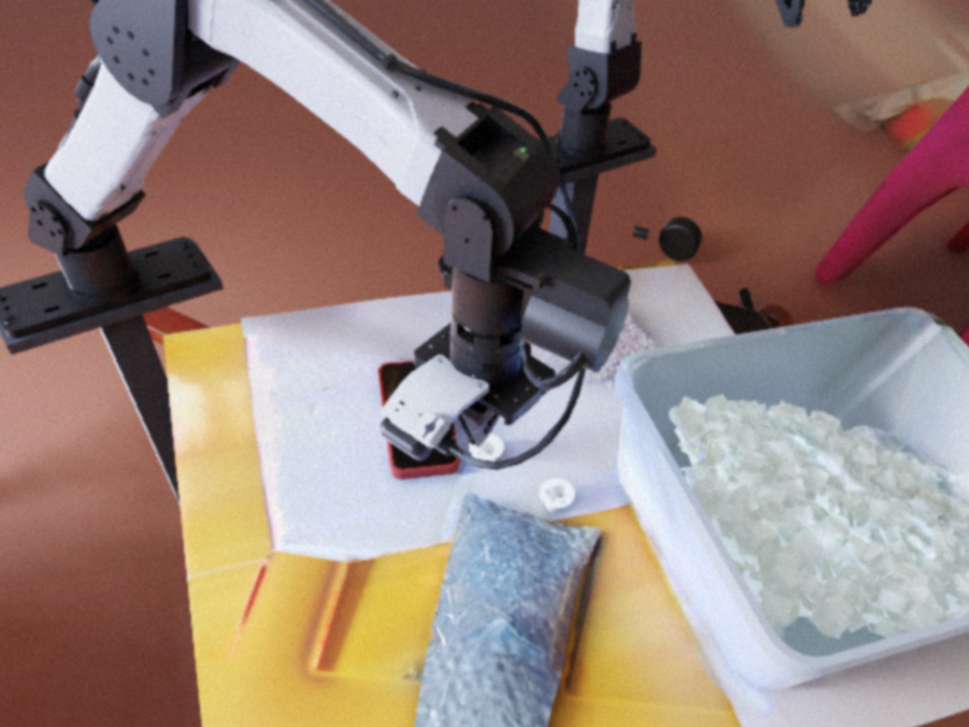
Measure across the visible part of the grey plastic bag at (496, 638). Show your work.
Real size ≈ 10.8 cm
Opposite edges: (432, 622), (564, 656)
Size in pixels = √((564 - 432)² + (656 - 622)²) = 136 px
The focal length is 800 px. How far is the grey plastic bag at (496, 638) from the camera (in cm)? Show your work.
Depth = focal length × real size / size in pixels = 800 × 10.8 / 136 = 63.5 cm
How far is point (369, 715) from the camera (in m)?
0.601
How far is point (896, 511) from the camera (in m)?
0.668
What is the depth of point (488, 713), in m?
0.593
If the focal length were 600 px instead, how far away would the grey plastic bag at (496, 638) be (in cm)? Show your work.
Depth = focal length × real size / size in pixels = 600 × 10.8 / 136 = 47.6 cm
